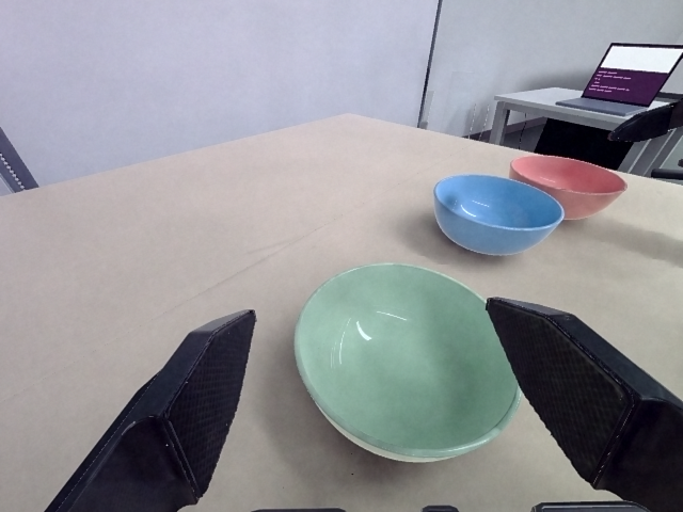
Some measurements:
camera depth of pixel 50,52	0.50 metres
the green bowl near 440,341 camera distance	0.22 metres
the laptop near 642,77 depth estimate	1.24 metres
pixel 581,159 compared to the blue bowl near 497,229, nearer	the blue bowl near 497,229
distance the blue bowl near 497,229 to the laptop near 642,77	1.66 metres
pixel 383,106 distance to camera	1.24 metres
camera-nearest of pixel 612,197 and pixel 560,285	pixel 560,285
